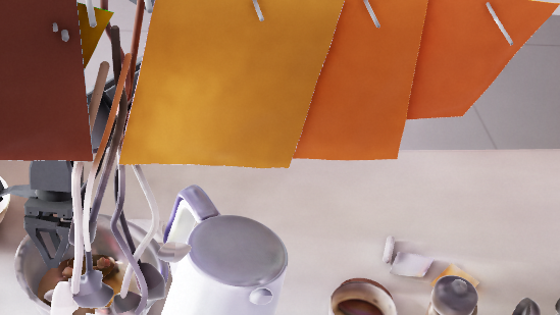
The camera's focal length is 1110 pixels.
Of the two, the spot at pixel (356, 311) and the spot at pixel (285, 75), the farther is the spot at pixel (356, 311).
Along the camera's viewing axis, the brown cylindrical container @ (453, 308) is 160.7 centimeters out.
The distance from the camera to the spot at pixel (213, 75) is 111.8 centimeters.
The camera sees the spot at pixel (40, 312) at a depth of 162.8 centimeters.
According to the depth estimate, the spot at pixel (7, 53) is 101.8 centimeters from the camera.
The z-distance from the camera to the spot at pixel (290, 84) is 115.4 centimeters.
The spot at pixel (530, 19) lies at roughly 121.4 centimeters from the camera.
